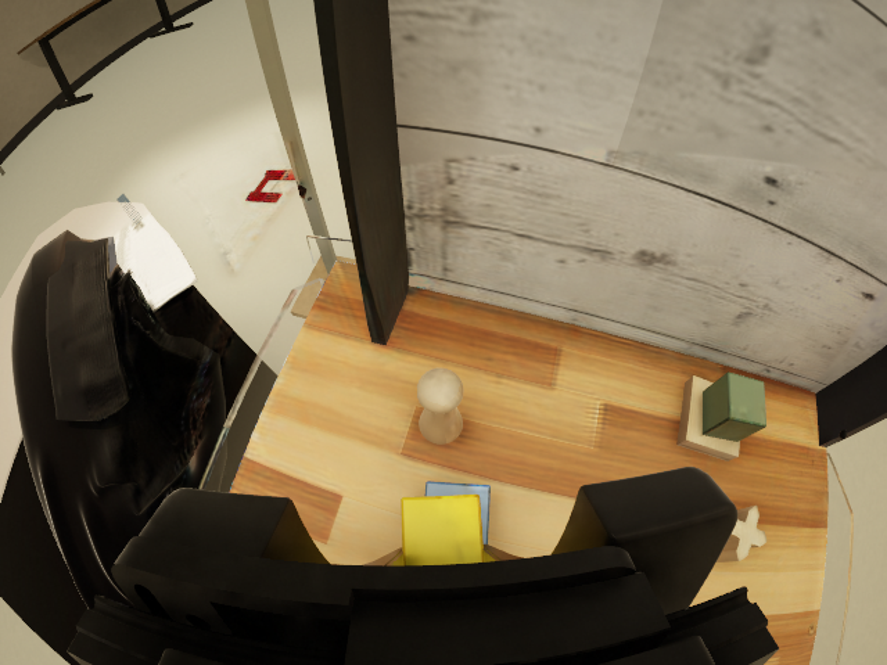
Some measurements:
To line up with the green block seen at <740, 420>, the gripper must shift right.
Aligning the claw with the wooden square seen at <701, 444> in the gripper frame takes 6.1 inches to the right and 0.1 inches up.
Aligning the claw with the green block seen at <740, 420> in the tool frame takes 6.3 inches to the right and 1.1 inches up.
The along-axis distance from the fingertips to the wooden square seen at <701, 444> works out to 2.2 inches.
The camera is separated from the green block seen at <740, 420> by 6.8 inches.
